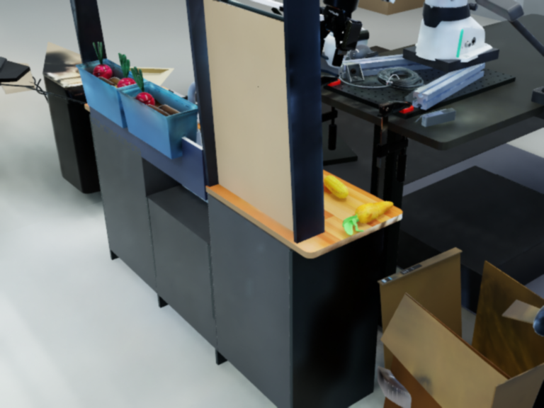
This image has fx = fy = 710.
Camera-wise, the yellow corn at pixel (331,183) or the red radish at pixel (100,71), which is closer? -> yellow corn
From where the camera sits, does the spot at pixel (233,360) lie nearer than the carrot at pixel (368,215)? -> nope
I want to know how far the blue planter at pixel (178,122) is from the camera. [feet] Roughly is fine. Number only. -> 6
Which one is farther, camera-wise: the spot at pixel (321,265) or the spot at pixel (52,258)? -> spot at pixel (52,258)
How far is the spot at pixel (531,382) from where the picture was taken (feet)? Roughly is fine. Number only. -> 5
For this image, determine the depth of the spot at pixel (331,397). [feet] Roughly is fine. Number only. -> 6
